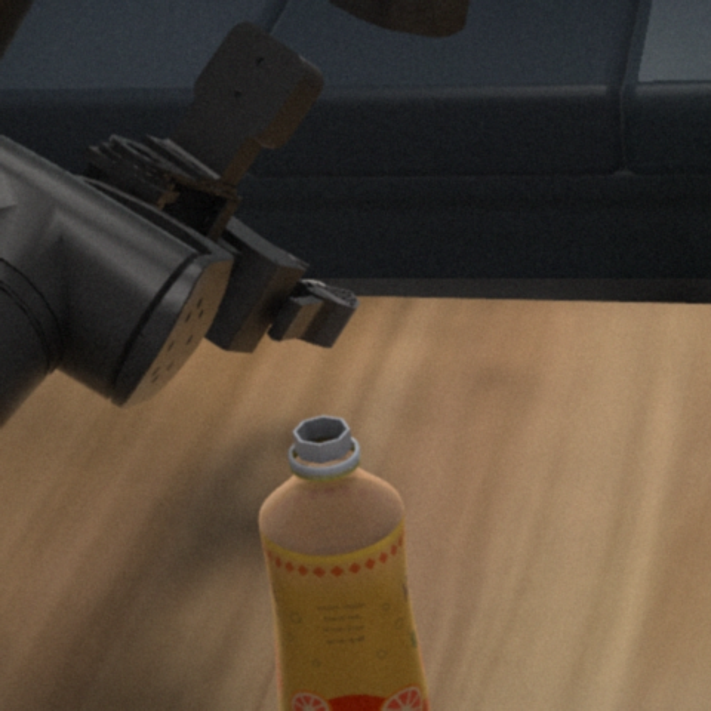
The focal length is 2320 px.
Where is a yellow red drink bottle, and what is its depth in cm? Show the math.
Position in the image: (314, 582)
Edges: (268, 574), (405, 559)
Span in pixels = sqrt((405 - 268)^2 + (574 - 559)^2) = 138 px
Real span ≈ 6.3 cm
Distance = focal length * real span / span in pixels = 2320 * 6.3 / 138 = 105.9 cm
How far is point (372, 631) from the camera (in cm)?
105.1
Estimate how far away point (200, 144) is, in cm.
115.0
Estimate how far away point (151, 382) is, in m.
1.026
